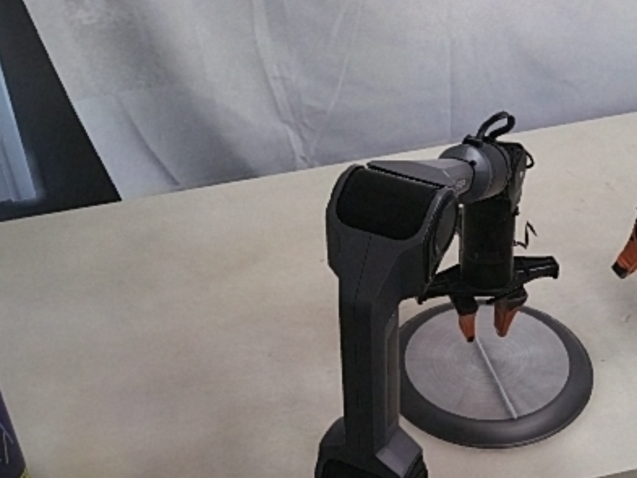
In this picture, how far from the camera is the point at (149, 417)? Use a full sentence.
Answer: The point at (149, 417) appears at a camera distance of 1.31 meters.
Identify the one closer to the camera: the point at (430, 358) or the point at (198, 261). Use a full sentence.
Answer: Of the point at (430, 358) and the point at (198, 261), the shallower in depth is the point at (430, 358).
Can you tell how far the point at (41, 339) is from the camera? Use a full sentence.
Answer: The depth of the point at (41, 339) is 1.43 meters.
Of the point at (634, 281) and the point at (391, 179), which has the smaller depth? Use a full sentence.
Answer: For the point at (634, 281) versus the point at (391, 179), closer to the camera is the point at (391, 179).
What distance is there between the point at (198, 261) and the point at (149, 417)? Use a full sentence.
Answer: The distance separating the point at (198, 261) and the point at (149, 417) is roughly 0.30 meters.
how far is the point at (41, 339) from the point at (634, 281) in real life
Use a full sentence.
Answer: From the point at (634, 281) to the point at (41, 339) it is 0.80 meters.
